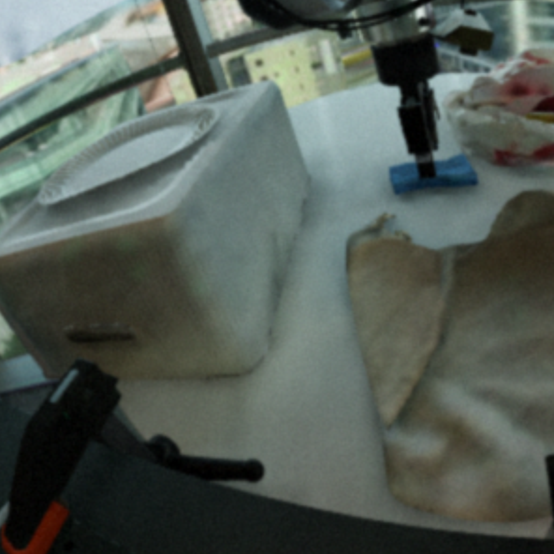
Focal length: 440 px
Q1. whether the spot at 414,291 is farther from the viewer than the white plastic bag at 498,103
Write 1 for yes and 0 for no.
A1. 0

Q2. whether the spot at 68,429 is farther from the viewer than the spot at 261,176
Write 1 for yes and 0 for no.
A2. 0

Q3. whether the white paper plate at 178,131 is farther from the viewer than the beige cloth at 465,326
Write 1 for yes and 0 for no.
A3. 1

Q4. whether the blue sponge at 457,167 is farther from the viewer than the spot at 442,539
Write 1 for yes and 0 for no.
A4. 1

